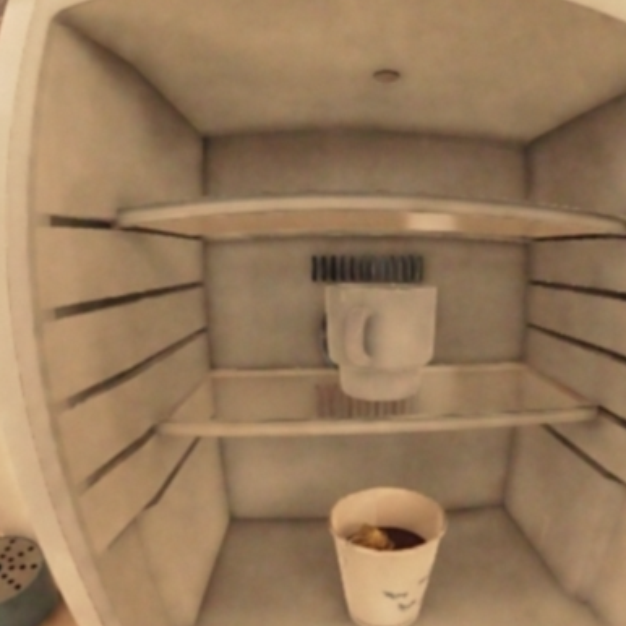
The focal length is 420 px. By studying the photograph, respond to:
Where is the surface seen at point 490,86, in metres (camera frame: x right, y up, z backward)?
(0.108, 0.150, -0.228)

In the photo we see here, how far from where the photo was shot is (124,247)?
0.21m

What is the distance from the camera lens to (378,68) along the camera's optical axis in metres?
0.22

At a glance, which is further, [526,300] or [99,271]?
[526,300]

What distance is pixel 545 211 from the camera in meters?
0.19

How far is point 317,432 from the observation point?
23.3 centimetres

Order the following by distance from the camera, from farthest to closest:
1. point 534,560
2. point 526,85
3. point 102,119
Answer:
point 534,560 > point 526,85 > point 102,119

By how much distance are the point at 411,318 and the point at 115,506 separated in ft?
0.65

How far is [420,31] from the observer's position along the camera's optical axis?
0.17 metres

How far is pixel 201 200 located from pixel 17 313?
0.10 meters

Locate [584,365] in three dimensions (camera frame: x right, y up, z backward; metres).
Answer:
(0.191, -0.032, -0.251)

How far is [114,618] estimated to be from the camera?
161 mm

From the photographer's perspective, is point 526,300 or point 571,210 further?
point 526,300

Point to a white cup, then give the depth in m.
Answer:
(385, 334), 0.248 m

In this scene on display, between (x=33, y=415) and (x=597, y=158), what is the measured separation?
1.152ft

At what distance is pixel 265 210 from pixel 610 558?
1.017 ft

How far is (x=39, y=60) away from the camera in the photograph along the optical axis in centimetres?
13.0

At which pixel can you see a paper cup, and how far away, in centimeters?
(391, 594), 21.3 centimeters

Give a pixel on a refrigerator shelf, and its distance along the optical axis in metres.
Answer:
(479, 393), 0.272 metres

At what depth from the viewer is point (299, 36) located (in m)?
0.18
